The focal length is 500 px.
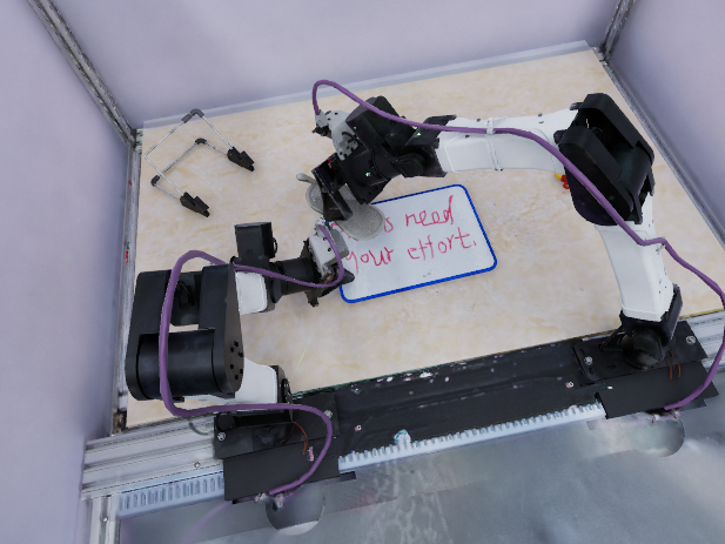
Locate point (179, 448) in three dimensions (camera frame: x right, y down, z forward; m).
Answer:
(-0.298, 0.287, 0.817)

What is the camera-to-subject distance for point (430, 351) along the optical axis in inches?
34.20

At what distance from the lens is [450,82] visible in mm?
1203

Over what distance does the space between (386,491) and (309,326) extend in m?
0.307

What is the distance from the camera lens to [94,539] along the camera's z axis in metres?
0.757

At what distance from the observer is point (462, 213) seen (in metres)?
1.005

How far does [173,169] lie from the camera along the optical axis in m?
1.124

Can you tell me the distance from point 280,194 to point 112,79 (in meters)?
0.457

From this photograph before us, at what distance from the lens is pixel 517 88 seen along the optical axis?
46.35 inches

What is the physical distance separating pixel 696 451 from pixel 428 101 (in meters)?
0.868

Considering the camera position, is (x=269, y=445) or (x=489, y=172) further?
(x=489, y=172)

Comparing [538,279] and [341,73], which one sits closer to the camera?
[538,279]

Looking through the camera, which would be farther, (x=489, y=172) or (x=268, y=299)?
(x=489, y=172)

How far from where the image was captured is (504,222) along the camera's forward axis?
3.254 ft

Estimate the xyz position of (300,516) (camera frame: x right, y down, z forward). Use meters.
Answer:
(-0.099, 0.389, 0.800)

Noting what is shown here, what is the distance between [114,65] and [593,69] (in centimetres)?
109.2

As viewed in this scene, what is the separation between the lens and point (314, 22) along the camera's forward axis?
1.078 metres

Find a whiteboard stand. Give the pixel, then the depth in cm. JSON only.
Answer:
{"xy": [186, 202], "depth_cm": 104.8}
